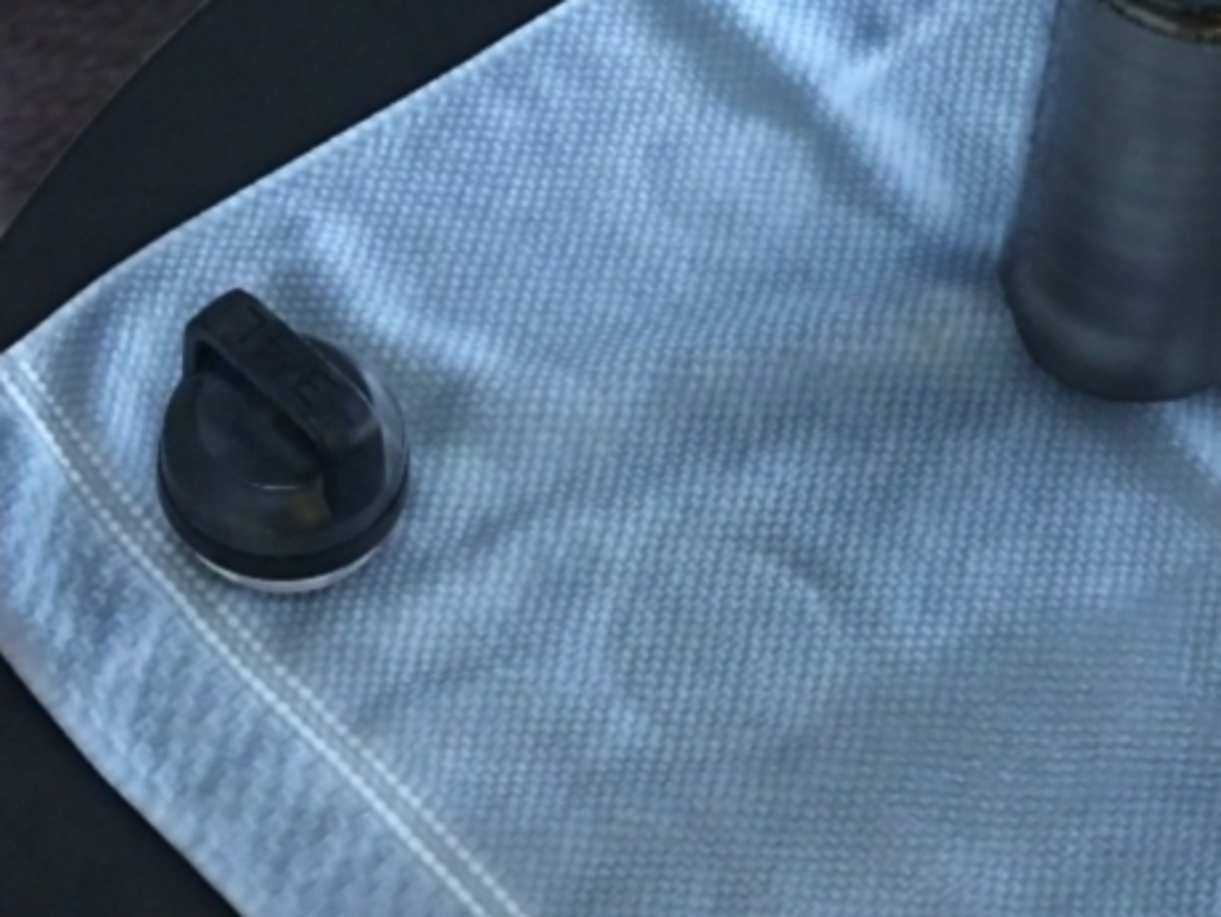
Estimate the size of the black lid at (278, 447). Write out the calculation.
Physical size ≈ 7.9 cm
Edges: (214, 568), (336, 340)
Apparent size = √((336 − 214)² + (568 − 340)²) = 259 px
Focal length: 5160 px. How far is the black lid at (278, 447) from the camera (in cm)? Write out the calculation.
Distance from the camera = focal length × physical size ÷ apparent size = 5160 × 7.9 ÷ 259 = 157.4 cm
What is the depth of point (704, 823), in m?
1.541
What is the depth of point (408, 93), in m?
1.710
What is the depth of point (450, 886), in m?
1.532
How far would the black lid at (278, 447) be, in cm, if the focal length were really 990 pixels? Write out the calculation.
Distance from the camera = focal length × physical size ÷ apparent size = 990 × 7.9 ÷ 259 = 30.2 cm
